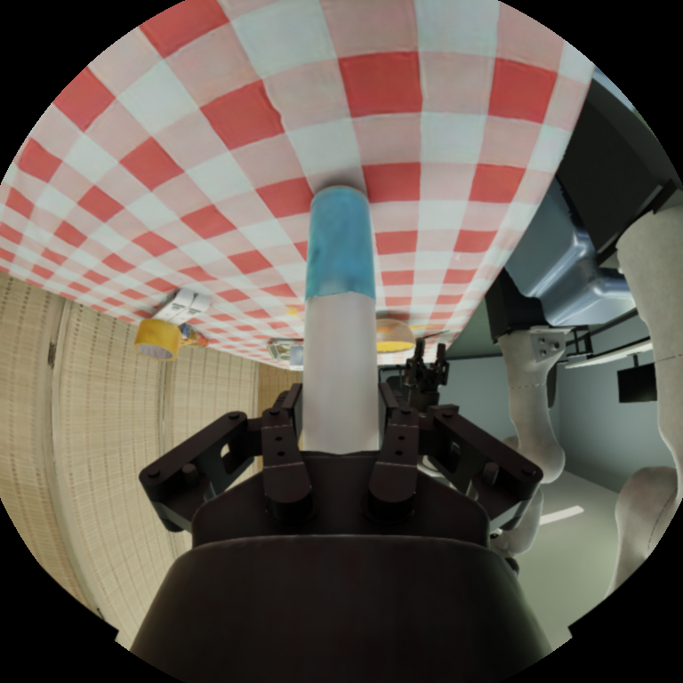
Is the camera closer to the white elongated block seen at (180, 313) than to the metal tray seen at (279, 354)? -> yep
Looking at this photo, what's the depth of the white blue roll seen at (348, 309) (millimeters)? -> 138 mm
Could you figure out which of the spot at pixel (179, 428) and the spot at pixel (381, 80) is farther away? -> the spot at pixel (179, 428)
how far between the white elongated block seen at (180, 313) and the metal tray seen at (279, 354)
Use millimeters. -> 469 mm
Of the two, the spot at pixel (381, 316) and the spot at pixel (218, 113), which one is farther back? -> the spot at pixel (381, 316)
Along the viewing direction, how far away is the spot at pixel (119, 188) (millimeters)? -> 128 mm
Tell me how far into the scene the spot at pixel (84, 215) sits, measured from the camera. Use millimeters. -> 138 mm
